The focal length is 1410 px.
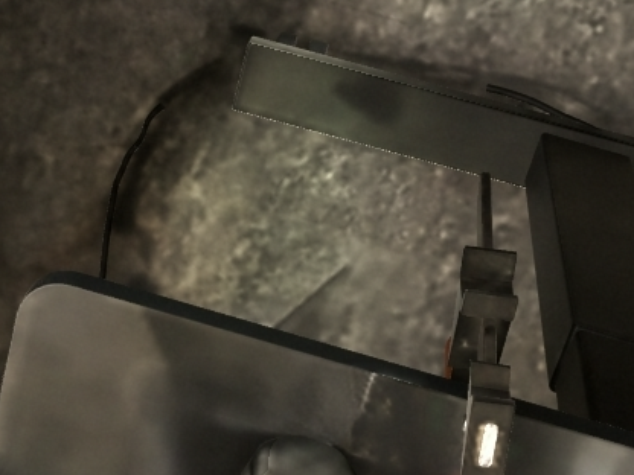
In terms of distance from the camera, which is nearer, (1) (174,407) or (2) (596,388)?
(1) (174,407)

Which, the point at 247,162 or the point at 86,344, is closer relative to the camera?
the point at 86,344

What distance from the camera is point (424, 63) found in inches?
50.45

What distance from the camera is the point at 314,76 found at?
1.205 metres

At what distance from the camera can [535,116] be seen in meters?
1.206

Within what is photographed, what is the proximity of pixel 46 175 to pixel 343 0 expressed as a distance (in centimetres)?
33.9

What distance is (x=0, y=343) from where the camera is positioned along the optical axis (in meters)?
1.440

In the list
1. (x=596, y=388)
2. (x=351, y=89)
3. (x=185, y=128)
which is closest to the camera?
(x=596, y=388)

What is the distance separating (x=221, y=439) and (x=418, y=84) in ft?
2.192

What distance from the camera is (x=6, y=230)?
1389 millimetres

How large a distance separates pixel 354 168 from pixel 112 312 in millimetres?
775

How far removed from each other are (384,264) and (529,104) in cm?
23.0

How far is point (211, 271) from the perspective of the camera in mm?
1385

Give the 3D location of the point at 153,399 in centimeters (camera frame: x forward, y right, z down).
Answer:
(58.3, -6.8, 6.7)

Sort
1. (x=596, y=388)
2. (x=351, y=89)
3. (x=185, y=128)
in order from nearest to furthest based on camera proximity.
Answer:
(x=596, y=388) < (x=351, y=89) < (x=185, y=128)

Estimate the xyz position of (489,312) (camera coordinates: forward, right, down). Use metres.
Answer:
(0.591, 0.072, 0.031)

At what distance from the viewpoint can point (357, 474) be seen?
1.923 feet

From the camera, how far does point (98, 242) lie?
1.385 m

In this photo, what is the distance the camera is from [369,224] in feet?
4.426

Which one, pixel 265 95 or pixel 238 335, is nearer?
pixel 238 335

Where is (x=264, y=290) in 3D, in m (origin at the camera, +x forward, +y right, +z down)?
(1.387, -0.052, 0.052)

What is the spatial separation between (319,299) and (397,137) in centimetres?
23.1

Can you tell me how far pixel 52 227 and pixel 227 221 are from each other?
0.175m
